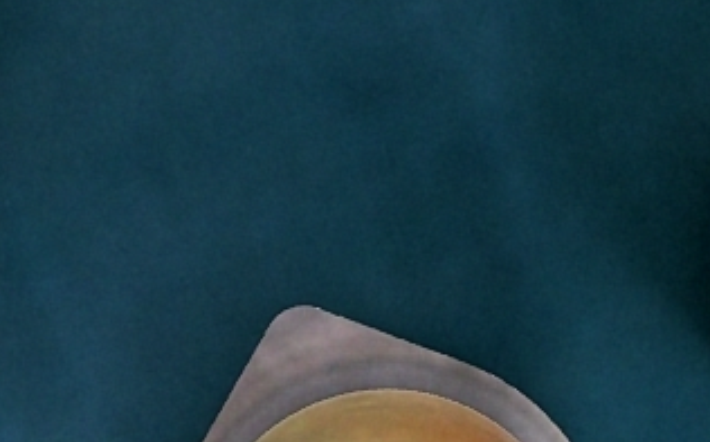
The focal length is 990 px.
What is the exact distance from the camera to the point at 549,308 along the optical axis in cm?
19.5

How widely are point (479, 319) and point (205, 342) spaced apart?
55 millimetres

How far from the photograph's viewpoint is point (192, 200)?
198 millimetres

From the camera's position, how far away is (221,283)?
19.7cm

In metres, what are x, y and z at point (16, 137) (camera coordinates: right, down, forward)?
(-0.067, -0.016, 0.200)

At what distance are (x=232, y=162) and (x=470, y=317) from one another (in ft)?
0.185

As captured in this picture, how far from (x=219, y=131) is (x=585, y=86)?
73 mm

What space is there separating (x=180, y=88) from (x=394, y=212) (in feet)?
0.161

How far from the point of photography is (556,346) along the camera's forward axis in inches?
7.68

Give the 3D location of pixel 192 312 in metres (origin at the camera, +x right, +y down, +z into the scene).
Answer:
(-0.032, 0.018, 0.197)

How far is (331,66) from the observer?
19.9 cm

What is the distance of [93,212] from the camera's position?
0.651ft

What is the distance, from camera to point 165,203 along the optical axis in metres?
0.198

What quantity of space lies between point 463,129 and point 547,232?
1.04 inches

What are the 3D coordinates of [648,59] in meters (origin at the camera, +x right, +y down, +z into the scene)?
(0.059, -0.032, 0.198)

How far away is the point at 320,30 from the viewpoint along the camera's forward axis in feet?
0.655

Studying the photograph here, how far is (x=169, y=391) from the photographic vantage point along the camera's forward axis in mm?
196
